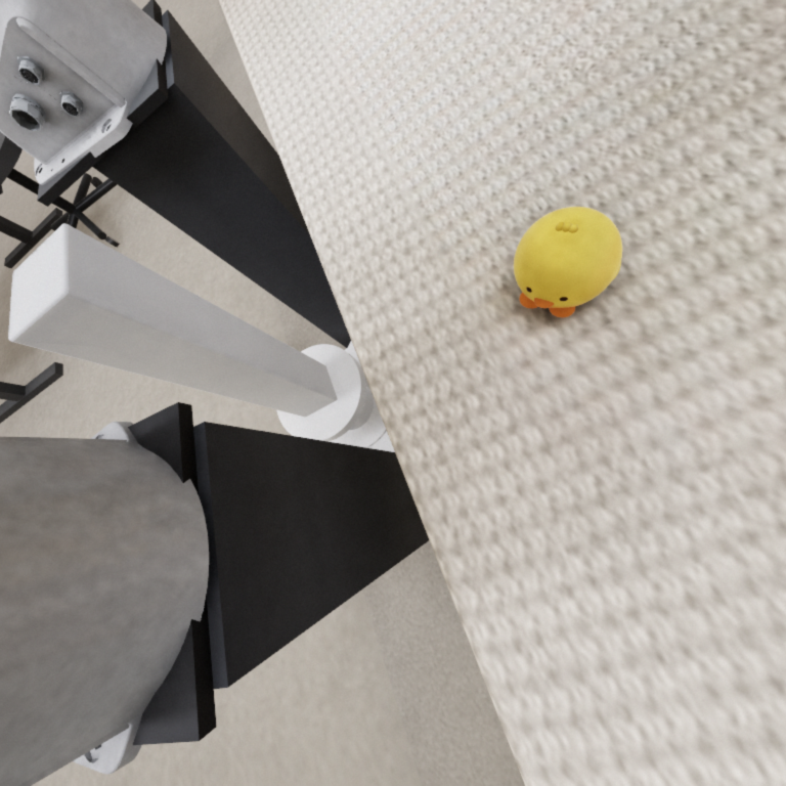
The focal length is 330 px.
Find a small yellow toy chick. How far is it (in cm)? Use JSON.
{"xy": [578, 242], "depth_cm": 11.1}
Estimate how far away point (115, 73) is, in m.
0.317
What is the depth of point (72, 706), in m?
0.136
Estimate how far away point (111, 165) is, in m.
0.379
